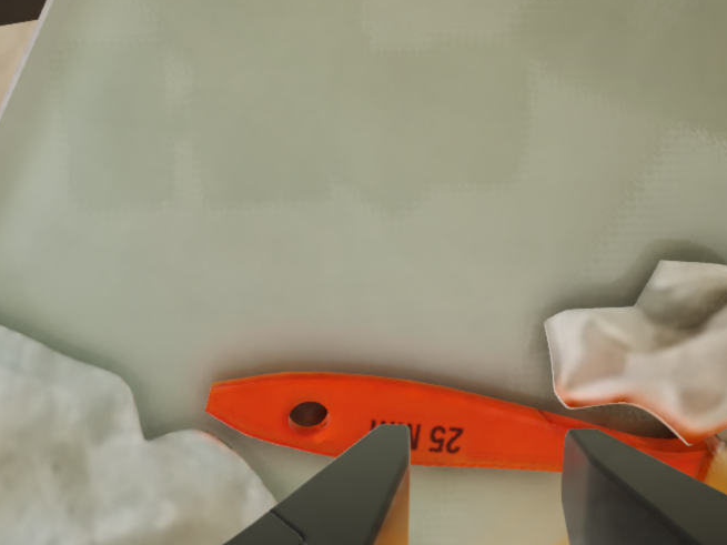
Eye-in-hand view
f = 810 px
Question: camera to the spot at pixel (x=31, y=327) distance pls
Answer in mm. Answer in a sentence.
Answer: It's 179 millimeters away.

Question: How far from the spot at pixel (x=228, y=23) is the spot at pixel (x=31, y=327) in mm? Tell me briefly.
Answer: About 78 millimeters, straight-line.

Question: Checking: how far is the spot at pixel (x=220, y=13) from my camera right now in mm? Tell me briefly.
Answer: About 162 millimeters from the camera.

